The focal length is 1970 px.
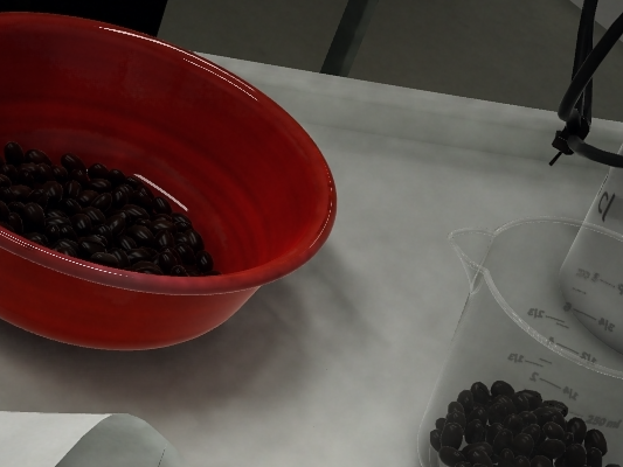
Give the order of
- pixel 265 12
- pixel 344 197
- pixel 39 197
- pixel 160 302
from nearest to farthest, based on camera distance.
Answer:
pixel 160 302, pixel 39 197, pixel 344 197, pixel 265 12

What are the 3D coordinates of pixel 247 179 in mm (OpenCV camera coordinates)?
(-24, -20, 733)

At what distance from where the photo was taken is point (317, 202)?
0.691 metres

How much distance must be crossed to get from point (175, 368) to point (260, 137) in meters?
0.103

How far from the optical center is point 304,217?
0.692 metres

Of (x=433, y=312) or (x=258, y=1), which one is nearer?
(x=433, y=312)

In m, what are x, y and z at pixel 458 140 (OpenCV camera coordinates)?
(0.063, -0.040, 0.847)

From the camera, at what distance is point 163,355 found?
68.0cm

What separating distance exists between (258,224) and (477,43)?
1.924 m

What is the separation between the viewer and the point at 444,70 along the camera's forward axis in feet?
8.279

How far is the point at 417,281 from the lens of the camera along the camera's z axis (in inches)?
30.15

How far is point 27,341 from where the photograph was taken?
66.3cm

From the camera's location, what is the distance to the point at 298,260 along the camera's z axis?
2.145 feet

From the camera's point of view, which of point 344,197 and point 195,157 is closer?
point 195,157

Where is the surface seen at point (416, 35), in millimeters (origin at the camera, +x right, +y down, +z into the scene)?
(137, -259, 2578)

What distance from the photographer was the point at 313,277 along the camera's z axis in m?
0.746

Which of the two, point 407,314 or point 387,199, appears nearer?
point 407,314

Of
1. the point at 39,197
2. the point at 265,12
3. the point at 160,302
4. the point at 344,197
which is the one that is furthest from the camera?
the point at 265,12

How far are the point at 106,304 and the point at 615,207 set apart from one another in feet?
0.733

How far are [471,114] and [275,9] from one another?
66.48 inches

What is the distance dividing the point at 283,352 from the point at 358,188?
0.409ft

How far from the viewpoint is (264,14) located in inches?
98.17

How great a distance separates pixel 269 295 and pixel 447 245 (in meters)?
0.098
